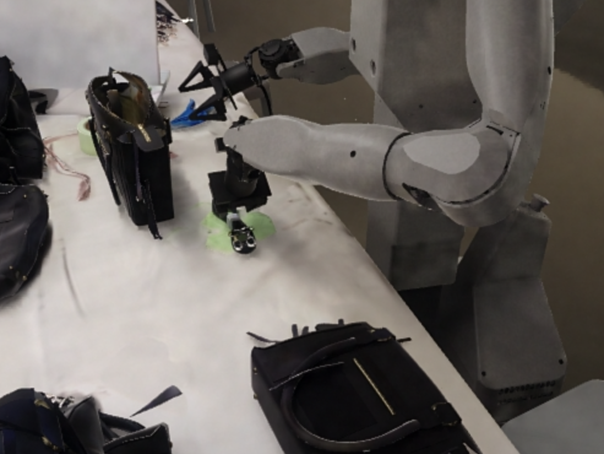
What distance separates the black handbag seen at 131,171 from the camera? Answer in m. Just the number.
1.43
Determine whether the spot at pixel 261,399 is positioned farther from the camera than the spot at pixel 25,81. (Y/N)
N
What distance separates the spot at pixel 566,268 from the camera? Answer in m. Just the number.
2.70
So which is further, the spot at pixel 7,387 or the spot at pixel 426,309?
spot at pixel 426,309
